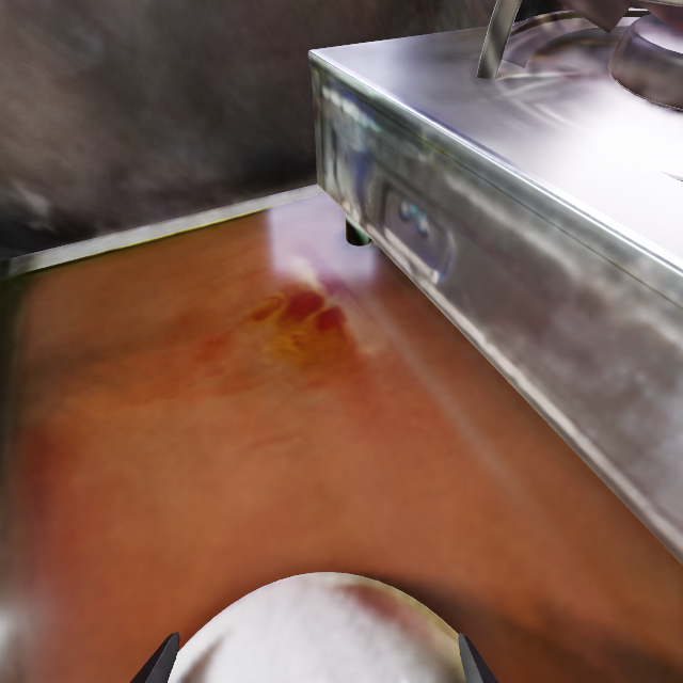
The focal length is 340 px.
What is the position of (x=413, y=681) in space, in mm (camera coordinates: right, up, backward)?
(17, -81, -81)

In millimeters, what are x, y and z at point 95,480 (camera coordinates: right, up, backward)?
(-114, -64, -155)

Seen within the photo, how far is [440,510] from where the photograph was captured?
14.7cm

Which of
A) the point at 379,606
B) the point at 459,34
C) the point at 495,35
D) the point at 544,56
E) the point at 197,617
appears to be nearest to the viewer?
the point at 379,606

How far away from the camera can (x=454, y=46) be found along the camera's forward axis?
20.7cm

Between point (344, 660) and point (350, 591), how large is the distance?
0.089 feet

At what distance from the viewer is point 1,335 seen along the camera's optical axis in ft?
0.674

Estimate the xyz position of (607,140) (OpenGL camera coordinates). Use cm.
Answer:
(10.3, 7.8, -13.0)

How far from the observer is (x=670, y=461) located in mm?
104

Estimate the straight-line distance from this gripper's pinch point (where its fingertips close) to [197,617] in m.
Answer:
0.061

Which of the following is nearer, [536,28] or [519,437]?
[519,437]

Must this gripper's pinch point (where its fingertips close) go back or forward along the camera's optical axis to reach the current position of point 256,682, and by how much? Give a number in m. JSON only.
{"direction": "back", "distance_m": 0.017}

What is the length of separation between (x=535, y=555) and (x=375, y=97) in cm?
21.4

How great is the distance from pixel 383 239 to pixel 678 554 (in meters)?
0.184

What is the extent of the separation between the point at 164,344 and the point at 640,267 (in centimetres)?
21.7

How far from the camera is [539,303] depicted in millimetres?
124

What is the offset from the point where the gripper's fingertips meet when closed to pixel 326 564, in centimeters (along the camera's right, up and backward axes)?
(0.0, -1.0, -4.1)

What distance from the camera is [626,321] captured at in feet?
0.325

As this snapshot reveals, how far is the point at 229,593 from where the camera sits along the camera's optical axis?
13.1cm

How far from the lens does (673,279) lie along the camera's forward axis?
3.32 inches

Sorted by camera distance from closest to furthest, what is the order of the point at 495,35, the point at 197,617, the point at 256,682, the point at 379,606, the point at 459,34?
the point at 256,682 → the point at 379,606 → the point at 197,617 → the point at 495,35 → the point at 459,34

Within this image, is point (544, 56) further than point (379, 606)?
Yes

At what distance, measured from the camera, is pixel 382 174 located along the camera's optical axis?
18.1cm

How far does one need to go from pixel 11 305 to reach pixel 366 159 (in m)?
0.245

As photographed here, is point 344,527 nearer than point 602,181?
No

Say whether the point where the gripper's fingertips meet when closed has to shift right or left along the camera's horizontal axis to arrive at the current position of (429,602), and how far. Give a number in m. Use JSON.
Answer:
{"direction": "right", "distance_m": 0.040}

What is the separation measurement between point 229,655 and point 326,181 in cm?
25.4
